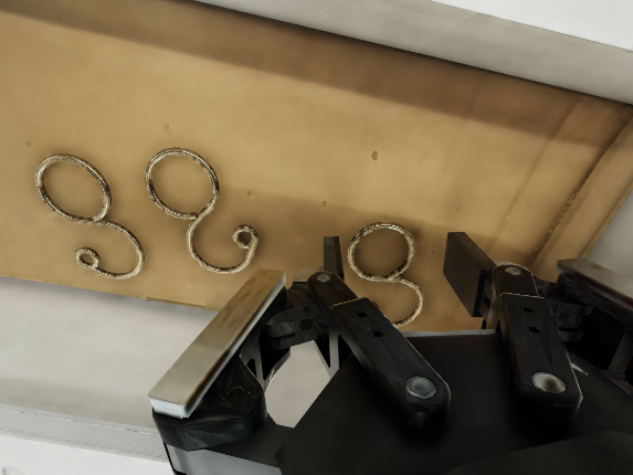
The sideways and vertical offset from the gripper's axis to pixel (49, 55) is 15 centimeters to the left and 8 centimeters up.
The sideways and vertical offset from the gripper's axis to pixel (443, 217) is 3 centimeters to the right and 1 centimeter up.
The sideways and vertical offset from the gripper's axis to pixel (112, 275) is 15 centimeters to the left and 3 centimeters down.
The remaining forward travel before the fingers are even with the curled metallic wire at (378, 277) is 2 centimeters.
